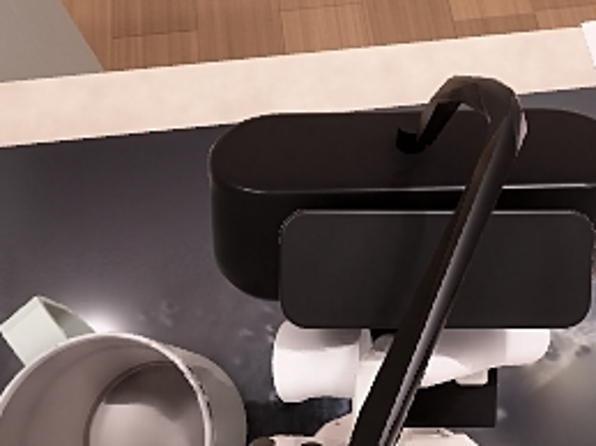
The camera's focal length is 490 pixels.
measured depth of the light grey cup @ 74,442	246 mm
depth reading for point 166,437	259 mm
point 507,394 camera range	270 mm
point 337,219 depth estimate	74 mm
range to point 171,320	296 mm
closest between point 440,150 and point 245,109	Point 440,150
point 173,60 depth from viewpoint	1290 mm
